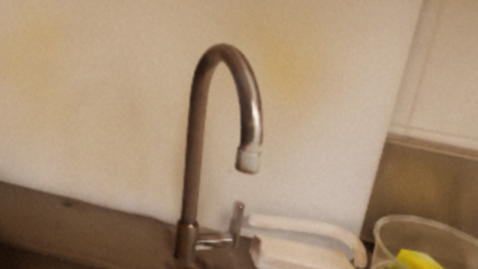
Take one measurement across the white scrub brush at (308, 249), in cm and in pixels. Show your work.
Real size ~ 12.7 cm
Opposite edges: (254, 236), (365, 264)
Size in pixels = sqrt((365 - 254)**2 + (264 - 236)**2) = 114 px
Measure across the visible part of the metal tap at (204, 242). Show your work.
Real size ~ 6.7 cm
Opposite edges: (174, 239), (231, 245)
Size in pixels = sqrt((231 - 174)**2 + (245 - 239)**2) = 57 px
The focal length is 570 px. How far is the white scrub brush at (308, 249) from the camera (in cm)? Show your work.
Depth = focal length * real size / size in pixels = 570 * 12.7 / 114 = 63.5 cm
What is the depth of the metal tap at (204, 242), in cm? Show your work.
Depth = focal length * real size / size in pixels = 570 * 6.7 / 57 = 67.0 cm
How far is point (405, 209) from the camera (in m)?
0.697
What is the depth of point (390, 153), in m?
0.675
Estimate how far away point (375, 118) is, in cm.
64.7
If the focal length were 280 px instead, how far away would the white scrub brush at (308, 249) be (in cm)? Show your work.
Depth = focal length * real size / size in pixels = 280 * 12.7 / 114 = 31.2 cm
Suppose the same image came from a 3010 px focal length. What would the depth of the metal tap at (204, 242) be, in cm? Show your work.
Depth = focal length * real size / size in pixels = 3010 * 6.7 / 57 = 353.8 cm
